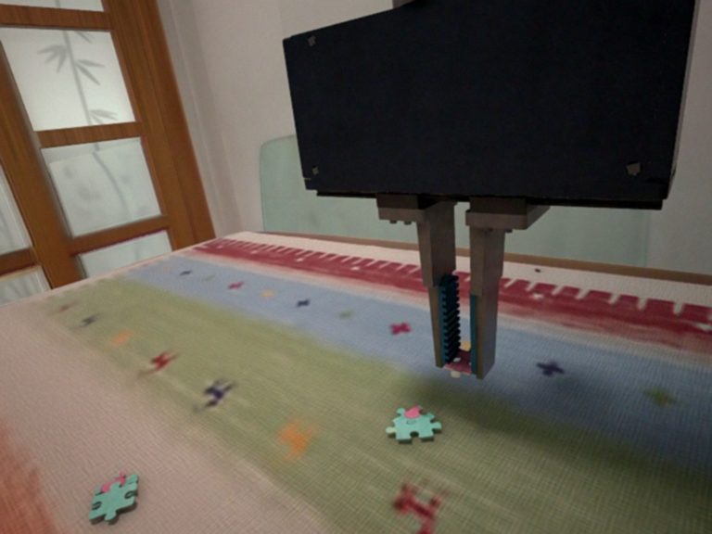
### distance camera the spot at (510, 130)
16.0 centimetres

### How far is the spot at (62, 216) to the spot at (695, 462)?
204.2 centimetres

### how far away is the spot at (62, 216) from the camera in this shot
172.7 centimetres

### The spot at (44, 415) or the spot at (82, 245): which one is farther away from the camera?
The spot at (82, 245)

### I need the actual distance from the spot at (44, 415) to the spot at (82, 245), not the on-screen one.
175.5 centimetres

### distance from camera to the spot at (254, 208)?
209.5 centimetres

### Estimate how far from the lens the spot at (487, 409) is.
25.1 centimetres

